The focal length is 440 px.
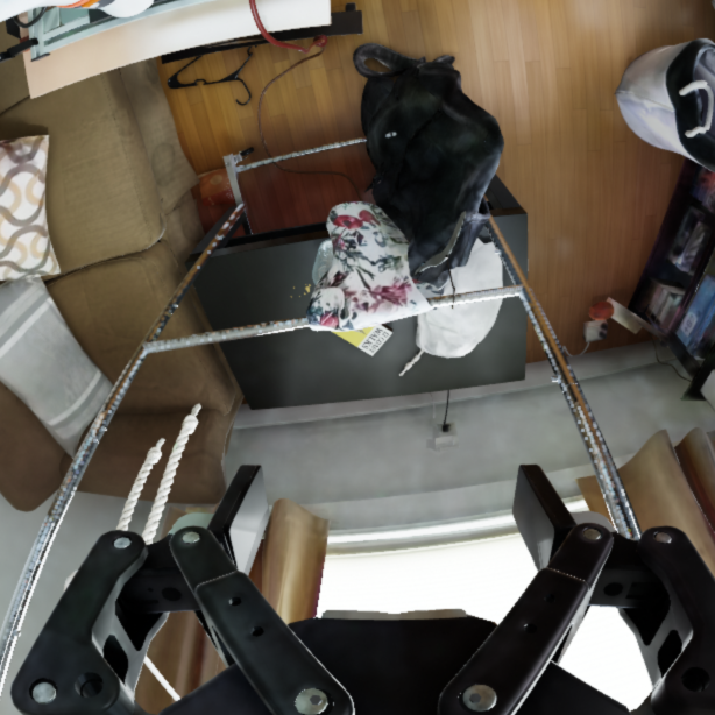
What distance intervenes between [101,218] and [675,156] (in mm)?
1929

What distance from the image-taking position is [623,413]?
1548mm

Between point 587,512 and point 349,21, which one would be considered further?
point 349,21

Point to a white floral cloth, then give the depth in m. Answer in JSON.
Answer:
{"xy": [360, 292], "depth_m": 0.733}

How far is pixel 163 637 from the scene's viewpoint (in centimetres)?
105.8

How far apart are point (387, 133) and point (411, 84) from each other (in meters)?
0.17

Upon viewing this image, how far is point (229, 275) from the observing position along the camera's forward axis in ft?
3.79

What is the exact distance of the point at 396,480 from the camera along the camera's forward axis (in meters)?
1.61

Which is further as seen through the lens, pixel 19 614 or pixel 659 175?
pixel 659 175

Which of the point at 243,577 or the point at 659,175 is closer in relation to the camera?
the point at 243,577

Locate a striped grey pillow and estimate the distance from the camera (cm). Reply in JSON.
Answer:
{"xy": [35, 366], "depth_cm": 119.9}

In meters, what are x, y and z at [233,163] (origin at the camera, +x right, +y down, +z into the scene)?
(-0.402, -0.606, 1.279)

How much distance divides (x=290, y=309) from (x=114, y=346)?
64.8 cm

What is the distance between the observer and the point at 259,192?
1.45m

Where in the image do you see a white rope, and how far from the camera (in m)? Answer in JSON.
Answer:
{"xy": [151, 526], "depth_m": 0.385}

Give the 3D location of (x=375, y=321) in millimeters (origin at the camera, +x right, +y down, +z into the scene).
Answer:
(29, -57, 709)

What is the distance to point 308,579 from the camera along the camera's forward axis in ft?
3.93

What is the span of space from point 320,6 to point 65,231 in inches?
37.09

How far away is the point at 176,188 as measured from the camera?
4.258 feet

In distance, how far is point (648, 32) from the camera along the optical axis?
0.96 meters

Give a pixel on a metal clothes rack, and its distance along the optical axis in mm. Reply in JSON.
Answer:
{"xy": [27, 578], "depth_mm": 413}
